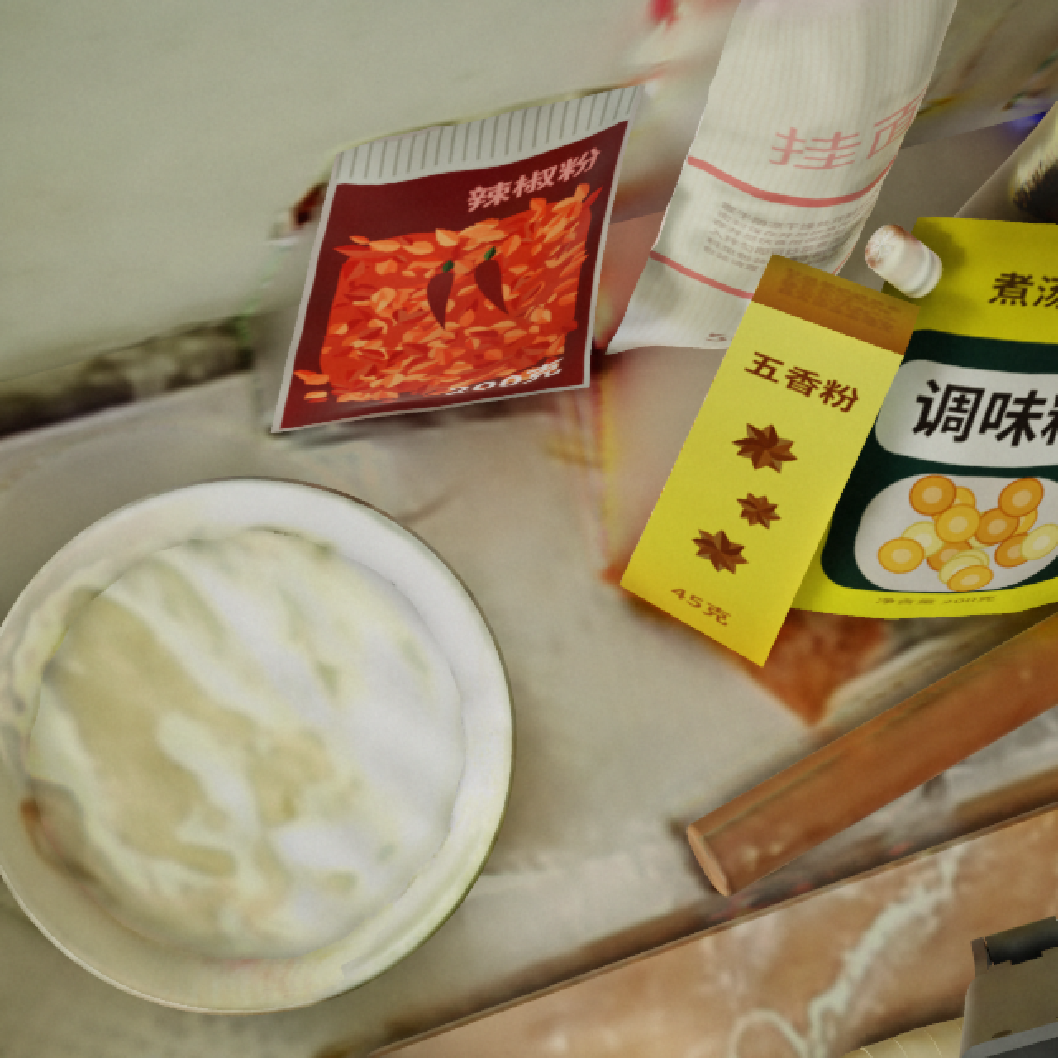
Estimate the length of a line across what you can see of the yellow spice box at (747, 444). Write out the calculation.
Actual size ≈ 5.5 cm
Edges: (694, 420), (843, 487)
Apparent size = √((843 − 694)² + (487 − 420)²) = 163 px
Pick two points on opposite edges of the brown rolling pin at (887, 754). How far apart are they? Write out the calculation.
Actual size ≈ 2.9 cm
Edges: (868, 720), (909, 791)
Apparent size = √((909 − 868)² + (791 − 720)²) = 82 px
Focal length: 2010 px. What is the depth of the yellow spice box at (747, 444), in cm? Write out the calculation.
Distance = focal length × actual size ÷ apparent size = 2010 × 5.5 ÷ 163 = 67.8 cm
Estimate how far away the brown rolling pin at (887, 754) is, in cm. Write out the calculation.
Distance = focal length × actual size ÷ apparent size = 2010 × 2.9 ÷ 82 = 71.1 cm
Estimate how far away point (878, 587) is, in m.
0.734
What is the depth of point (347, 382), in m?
0.719
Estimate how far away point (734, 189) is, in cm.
62.0
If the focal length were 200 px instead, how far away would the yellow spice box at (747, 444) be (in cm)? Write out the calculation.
Distance = focal length × actual size ÷ apparent size = 200 × 5.5 ÷ 163 = 6.7 cm
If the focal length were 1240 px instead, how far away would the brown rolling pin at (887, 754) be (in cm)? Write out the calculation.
Distance = focal length × actual size ÷ apparent size = 1240 × 2.9 ÷ 82 = 43.9 cm
